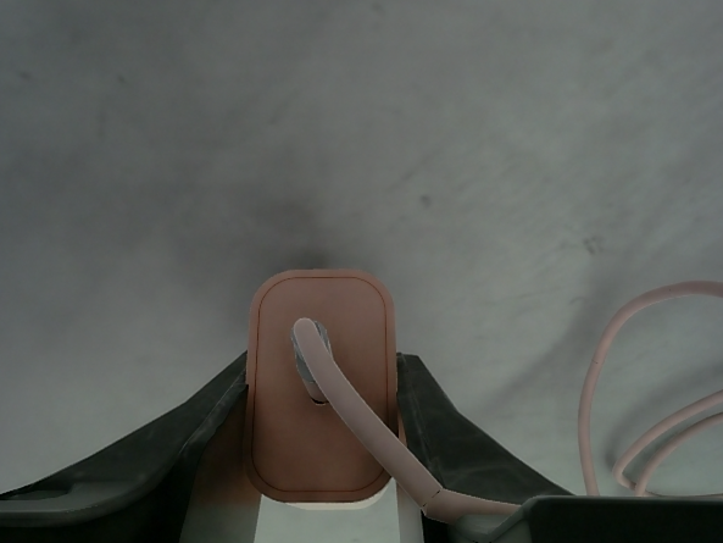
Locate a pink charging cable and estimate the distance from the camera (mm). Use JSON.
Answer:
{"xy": [377, 445], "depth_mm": 70}

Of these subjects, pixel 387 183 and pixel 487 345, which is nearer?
pixel 387 183

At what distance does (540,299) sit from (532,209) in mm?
32

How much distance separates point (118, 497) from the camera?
2.76 inches

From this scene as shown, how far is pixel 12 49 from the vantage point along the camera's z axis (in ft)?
0.41

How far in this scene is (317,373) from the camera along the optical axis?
0.257 feet

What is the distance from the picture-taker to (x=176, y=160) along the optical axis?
14.2cm

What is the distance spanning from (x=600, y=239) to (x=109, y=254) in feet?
0.40

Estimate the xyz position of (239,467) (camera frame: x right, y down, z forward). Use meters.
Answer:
(-0.021, 0.034, 0.114)

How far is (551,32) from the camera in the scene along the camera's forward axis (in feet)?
0.41

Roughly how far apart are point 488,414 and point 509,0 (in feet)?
0.44

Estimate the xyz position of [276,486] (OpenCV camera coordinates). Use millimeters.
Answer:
(-15, 37, 113)

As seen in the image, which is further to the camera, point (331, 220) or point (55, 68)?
point (331, 220)

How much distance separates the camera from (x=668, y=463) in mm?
236

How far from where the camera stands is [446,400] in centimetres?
11.3

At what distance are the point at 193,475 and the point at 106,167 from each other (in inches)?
3.28

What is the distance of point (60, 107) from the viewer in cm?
13.3

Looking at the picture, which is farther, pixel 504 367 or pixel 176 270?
pixel 504 367
